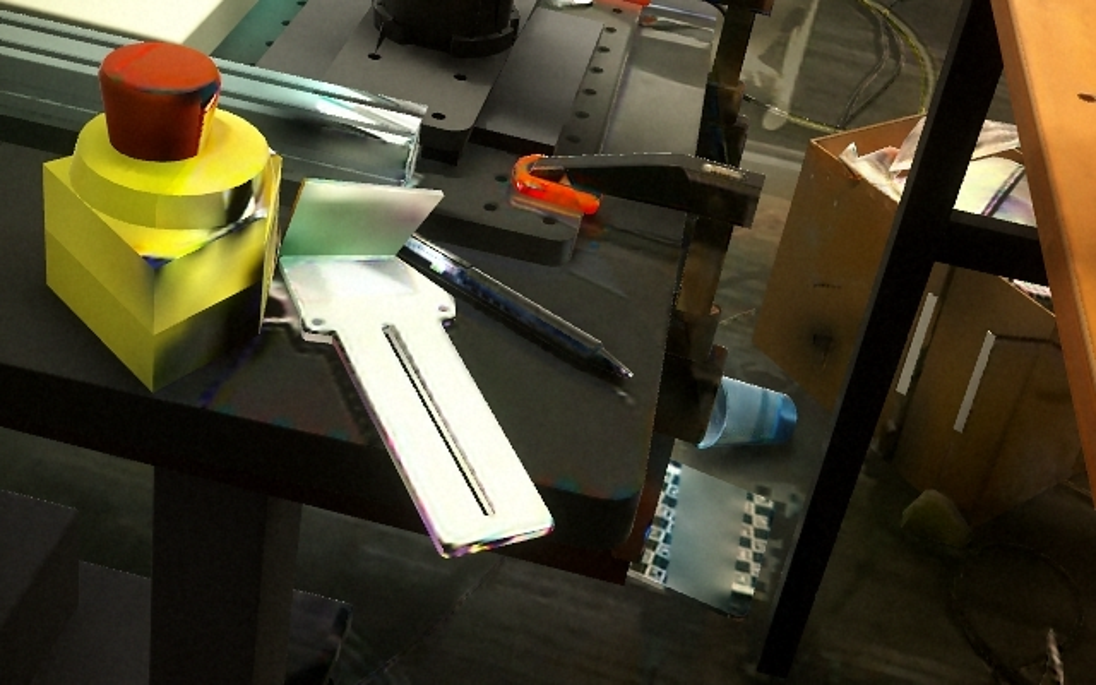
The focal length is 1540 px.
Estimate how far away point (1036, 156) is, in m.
0.65
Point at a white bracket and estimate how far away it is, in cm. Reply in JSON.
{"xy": [348, 240], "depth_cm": 61.1}
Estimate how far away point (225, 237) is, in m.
0.53
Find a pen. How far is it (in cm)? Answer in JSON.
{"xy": [456, 266], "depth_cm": 61.1}
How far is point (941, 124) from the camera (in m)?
1.21
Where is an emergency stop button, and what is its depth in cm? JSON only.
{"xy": [194, 244], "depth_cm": 52.0}
